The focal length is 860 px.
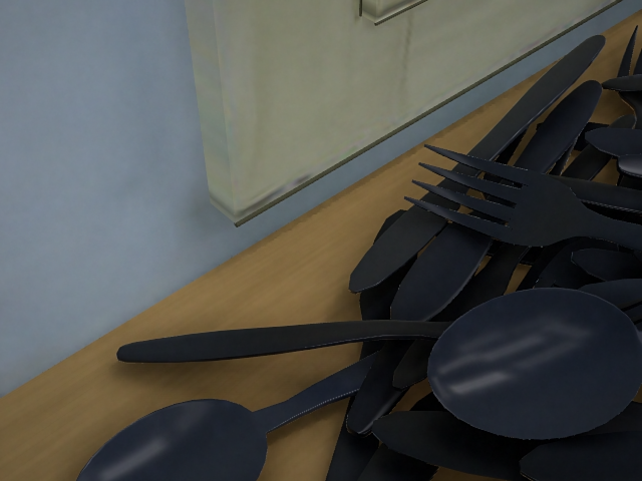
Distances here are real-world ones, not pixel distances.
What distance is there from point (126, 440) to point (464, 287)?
10.7 cm

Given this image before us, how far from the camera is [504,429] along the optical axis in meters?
0.21

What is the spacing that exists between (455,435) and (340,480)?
0.108ft

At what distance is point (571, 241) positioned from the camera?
0.28m

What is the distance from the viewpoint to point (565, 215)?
252 mm

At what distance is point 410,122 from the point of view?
0.996 feet

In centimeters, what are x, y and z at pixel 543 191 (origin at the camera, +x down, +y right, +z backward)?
(-1.5, 6.7, -25.9)

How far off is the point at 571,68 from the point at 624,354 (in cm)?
14.0

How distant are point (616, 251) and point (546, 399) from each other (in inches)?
2.85

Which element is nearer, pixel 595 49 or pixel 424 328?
pixel 424 328

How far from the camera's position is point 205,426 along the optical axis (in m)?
0.24

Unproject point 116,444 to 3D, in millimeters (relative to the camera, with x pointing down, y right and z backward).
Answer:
(54, -54, -230)

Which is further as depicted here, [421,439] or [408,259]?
[408,259]

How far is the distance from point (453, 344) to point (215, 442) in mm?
71

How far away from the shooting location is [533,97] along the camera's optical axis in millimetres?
308

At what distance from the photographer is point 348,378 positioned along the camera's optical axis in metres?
0.24

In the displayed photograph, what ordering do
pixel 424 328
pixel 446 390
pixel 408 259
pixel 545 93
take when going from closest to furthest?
1. pixel 446 390
2. pixel 424 328
3. pixel 408 259
4. pixel 545 93

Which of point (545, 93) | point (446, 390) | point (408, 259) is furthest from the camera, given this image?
point (545, 93)

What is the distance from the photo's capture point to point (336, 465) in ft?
0.75

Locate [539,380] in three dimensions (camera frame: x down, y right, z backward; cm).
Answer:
(3.5, 5.4, -21.6)

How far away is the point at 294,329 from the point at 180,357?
1.31 inches

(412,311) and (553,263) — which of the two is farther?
(553,263)

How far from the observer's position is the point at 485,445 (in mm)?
217
